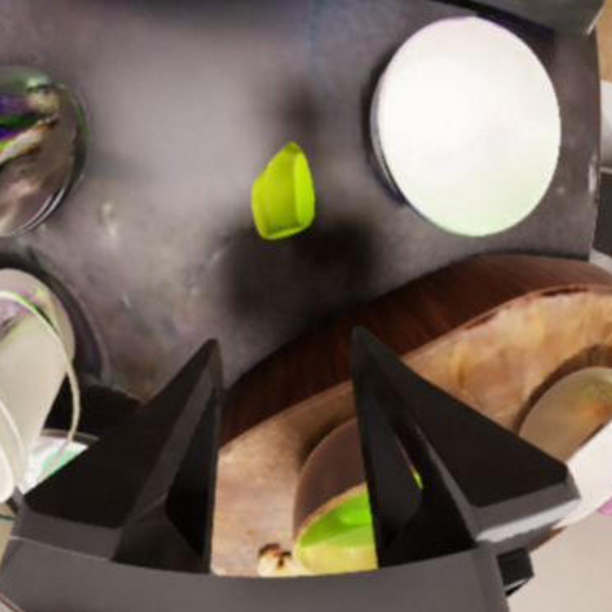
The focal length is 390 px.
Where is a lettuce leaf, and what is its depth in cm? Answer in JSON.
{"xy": [290, 200], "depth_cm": 22.9}
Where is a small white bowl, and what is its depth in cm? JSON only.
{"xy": [452, 96], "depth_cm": 20.8}
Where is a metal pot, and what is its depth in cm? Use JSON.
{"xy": [28, 149], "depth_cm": 14.9}
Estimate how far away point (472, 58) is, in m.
0.18
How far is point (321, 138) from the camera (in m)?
0.22
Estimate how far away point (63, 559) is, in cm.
3.6
